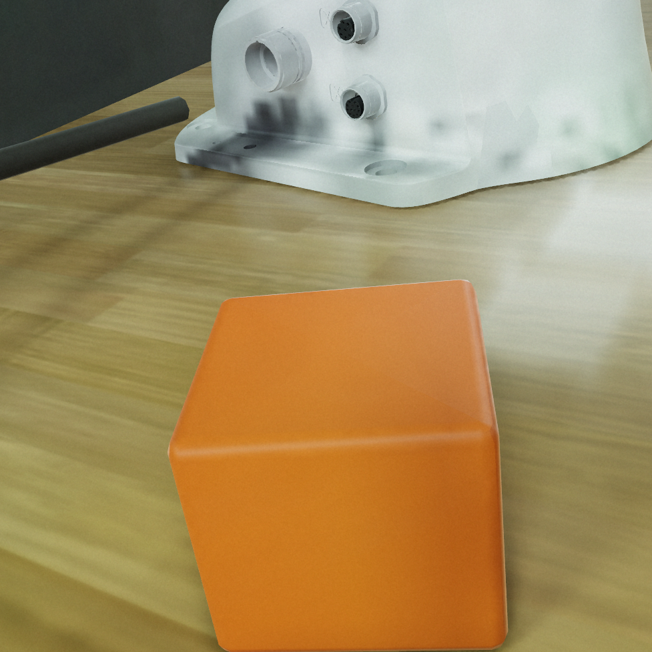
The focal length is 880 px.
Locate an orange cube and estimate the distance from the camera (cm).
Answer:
(291,496), 13.9 cm

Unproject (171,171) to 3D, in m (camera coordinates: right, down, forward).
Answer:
(-0.073, -0.073, 0.410)

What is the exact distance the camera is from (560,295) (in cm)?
26.0

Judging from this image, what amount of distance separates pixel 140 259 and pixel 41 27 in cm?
31.4

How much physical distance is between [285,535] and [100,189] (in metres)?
0.29

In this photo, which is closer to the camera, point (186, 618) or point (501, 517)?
point (501, 517)

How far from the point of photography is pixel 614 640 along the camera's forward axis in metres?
0.15

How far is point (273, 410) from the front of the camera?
141 mm

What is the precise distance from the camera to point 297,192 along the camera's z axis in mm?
363

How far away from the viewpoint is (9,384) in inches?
10.09

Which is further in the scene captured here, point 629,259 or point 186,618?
point 629,259

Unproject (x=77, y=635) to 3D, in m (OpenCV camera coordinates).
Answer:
(-0.048, 0.060, 0.169)

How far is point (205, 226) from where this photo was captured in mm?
344

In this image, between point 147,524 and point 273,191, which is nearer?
point 147,524

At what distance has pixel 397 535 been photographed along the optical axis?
141 millimetres

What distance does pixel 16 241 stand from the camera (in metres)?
0.36

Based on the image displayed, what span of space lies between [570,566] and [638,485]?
28 millimetres
